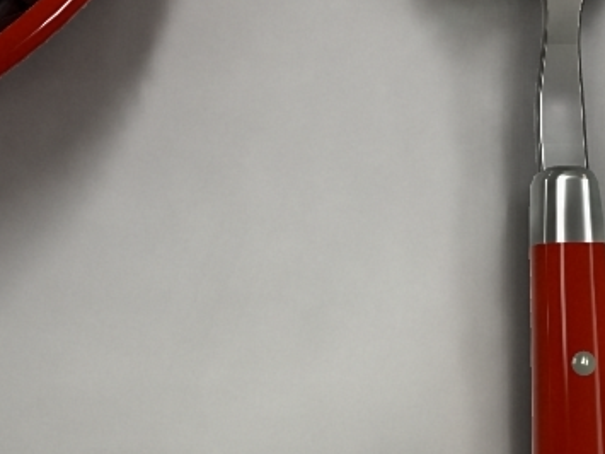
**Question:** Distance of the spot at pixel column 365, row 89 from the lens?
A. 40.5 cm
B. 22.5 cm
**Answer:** B

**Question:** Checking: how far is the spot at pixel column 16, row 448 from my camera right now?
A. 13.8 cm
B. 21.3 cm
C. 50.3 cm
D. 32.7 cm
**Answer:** B

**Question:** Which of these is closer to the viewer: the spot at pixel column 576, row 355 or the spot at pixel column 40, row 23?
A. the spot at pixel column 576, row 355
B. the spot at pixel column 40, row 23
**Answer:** B

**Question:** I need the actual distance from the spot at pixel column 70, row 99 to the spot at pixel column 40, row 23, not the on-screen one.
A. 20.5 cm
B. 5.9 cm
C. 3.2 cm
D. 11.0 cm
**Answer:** B

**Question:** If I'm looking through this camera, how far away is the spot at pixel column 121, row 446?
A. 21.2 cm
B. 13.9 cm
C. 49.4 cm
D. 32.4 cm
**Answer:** A

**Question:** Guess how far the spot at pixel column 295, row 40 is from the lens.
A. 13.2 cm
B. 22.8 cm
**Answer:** B

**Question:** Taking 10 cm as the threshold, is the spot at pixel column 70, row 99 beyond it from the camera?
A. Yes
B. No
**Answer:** A

